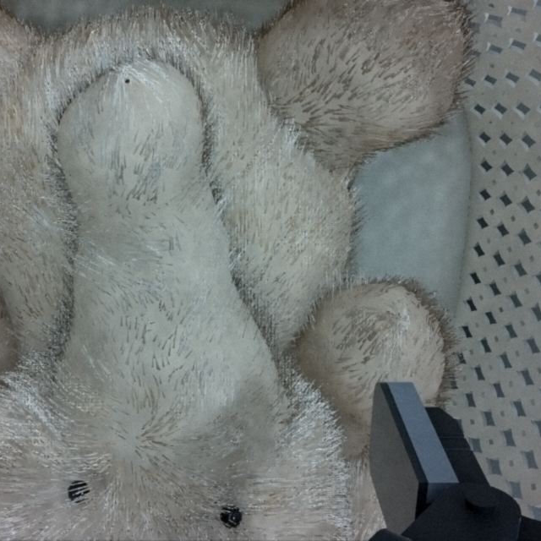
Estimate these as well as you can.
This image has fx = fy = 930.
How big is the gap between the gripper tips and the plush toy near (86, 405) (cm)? 3.1 centimeters
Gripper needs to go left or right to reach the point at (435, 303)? right
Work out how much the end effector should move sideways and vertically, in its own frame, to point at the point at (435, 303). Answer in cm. right 7.9 centimeters, then down 1.3 centimeters
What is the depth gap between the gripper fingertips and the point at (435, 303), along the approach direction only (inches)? 3.2 inches
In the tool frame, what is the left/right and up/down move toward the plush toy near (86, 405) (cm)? left 1.9 centimeters, then down 1.2 centimeters
